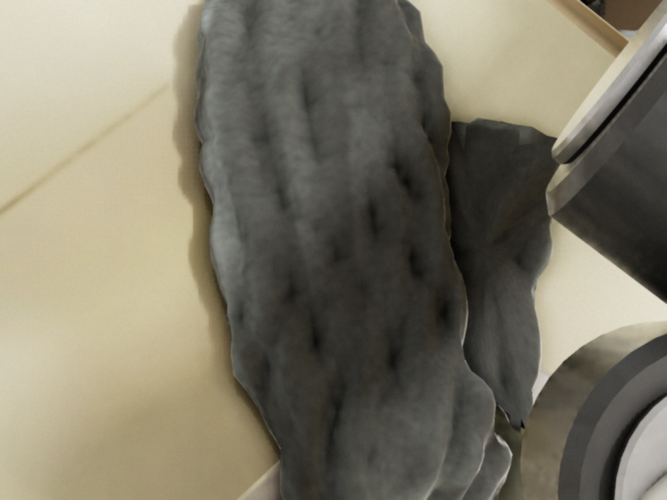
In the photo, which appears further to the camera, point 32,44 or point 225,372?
point 32,44

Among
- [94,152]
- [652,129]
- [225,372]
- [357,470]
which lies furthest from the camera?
[94,152]

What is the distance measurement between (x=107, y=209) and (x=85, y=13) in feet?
0.278

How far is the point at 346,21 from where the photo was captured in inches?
18.29

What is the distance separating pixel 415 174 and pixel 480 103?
5.1 centimetres

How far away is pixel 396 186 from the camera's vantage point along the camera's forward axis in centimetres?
43.8

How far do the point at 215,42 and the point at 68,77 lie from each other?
2.40 inches

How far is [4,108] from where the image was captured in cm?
47.2

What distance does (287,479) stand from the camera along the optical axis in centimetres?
40.5

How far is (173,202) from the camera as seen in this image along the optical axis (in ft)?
1.501

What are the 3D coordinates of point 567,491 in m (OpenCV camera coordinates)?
(0.039, 0.040, 0.211)

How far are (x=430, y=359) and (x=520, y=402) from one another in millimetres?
35

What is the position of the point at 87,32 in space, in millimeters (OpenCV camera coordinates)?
(-93, -82, 486)

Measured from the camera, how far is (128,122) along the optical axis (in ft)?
1.544

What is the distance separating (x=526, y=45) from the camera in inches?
19.26

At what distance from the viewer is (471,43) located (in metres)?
0.489

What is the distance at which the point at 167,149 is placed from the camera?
46.6 cm

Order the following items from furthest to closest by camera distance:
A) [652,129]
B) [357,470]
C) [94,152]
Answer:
[94,152] > [357,470] > [652,129]

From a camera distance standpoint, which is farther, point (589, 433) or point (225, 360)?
point (225, 360)

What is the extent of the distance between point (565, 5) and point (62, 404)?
0.243 m

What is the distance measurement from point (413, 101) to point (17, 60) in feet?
0.492

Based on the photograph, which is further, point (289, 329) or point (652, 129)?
point (289, 329)

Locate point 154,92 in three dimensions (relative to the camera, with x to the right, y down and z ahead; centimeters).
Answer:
(-6.6, -5.9, 47.6)
